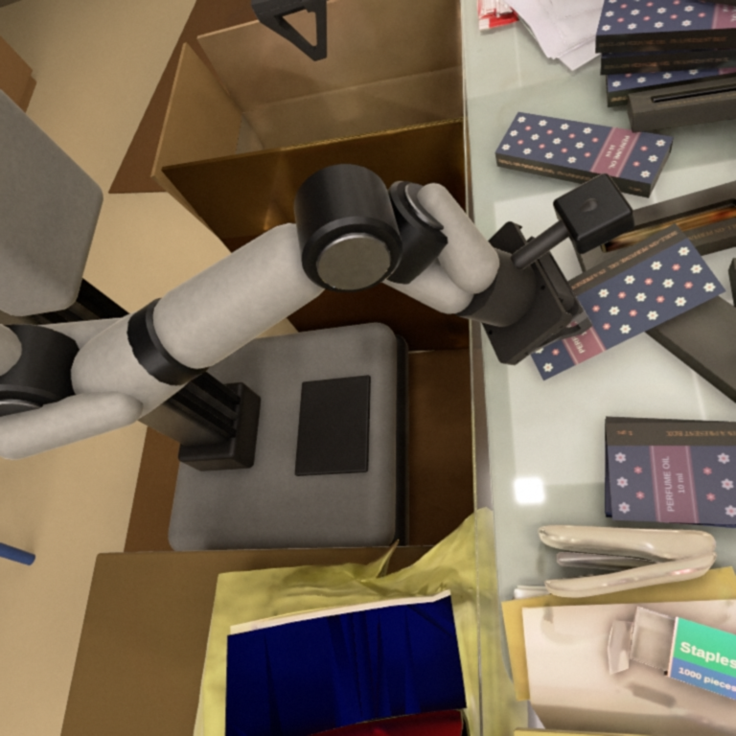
Tell me the distance from the viewpoint to the blue floral box at x=657, y=273.
525 mm.
Please give distance of the yellow envelope at x=707, y=589 from the blue floral box at x=657, y=273.
261 mm.
What's the distance to the yellow envelope at x=707, y=589 from the camera position?
442 mm.
What's the range from the camera to pixel x=605, y=701?
430 mm.
Camera-to-pixel x=80, y=393 range?
443 mm.
Estimate how far from the lens pixel x=635, y=434 is.
487 mm.
